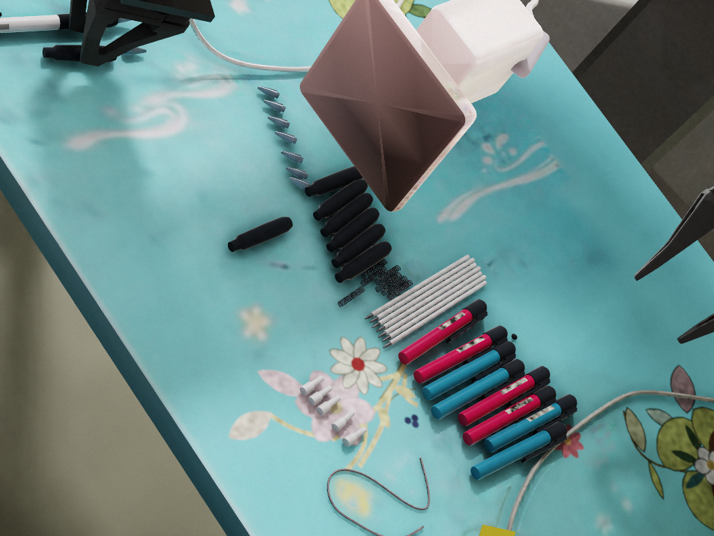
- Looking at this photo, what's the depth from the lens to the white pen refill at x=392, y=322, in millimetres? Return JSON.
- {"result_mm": 1131}
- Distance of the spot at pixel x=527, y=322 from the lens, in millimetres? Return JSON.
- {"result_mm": 1186}
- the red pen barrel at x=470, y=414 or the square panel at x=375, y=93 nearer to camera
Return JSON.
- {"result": "square panel"}
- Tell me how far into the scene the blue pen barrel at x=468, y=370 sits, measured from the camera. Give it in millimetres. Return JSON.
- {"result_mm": 1130}
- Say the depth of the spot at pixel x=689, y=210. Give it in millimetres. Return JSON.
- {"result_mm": 1127}
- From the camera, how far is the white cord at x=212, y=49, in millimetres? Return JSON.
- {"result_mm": 1161}
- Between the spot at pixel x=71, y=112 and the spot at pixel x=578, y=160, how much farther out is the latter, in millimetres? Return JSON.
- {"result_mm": 176}
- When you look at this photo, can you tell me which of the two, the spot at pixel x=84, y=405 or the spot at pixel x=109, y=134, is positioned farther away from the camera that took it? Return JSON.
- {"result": "spot at pixel x=84, y=405"}
